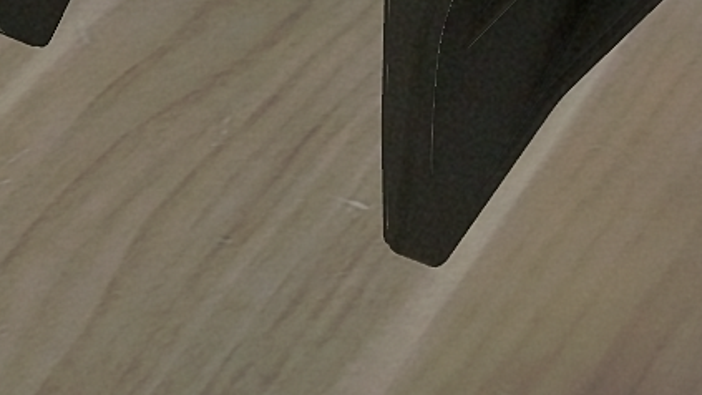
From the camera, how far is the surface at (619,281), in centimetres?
about 84.3cm
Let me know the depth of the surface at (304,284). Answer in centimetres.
about 84.0cm
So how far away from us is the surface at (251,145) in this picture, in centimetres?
about 90.2cm
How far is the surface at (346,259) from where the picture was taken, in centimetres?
about 85.1cm
